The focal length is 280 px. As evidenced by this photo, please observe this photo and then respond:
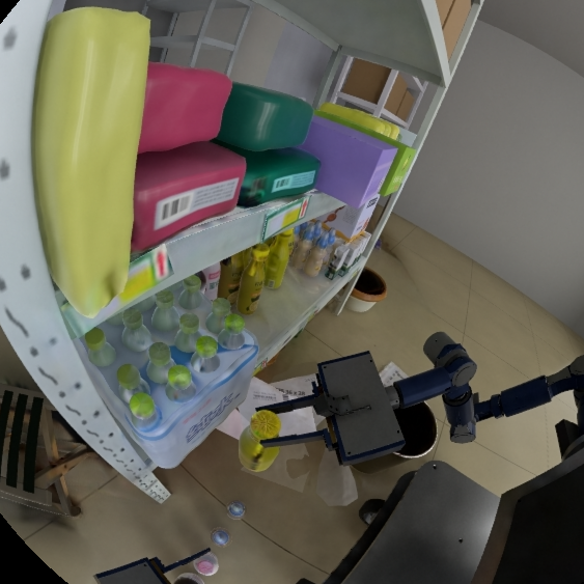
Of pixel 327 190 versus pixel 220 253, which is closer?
pixel 220 253

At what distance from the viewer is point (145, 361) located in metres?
0.372

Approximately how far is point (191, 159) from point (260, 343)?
1.815 feet

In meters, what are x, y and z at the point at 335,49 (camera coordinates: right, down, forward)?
(0.148, -0.991, 0.830)

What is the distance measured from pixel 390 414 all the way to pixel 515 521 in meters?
0.310

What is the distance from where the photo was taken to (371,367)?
38.8cm

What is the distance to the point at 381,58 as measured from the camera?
773mm

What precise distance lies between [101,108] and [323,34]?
3.630ft

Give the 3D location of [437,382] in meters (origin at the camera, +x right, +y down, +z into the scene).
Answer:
(0.204, 0.134, 0.350)

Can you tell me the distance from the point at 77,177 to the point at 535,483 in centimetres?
63.1

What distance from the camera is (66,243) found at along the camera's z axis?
100mm

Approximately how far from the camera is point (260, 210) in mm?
298

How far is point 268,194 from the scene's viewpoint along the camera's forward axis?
0.289 meters

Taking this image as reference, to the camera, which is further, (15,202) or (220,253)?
(220,253)

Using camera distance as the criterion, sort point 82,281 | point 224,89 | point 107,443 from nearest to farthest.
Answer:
1. point 82,281
2. point 224,89
3. point 107,443

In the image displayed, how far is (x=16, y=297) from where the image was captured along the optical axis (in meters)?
0.109

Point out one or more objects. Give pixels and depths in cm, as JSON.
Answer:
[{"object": "wooden folding stool", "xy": [45, 415], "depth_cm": 42.9}, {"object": "dark green package", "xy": [242, 113], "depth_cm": 22.8}]

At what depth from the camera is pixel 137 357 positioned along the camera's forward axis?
1.221 feet
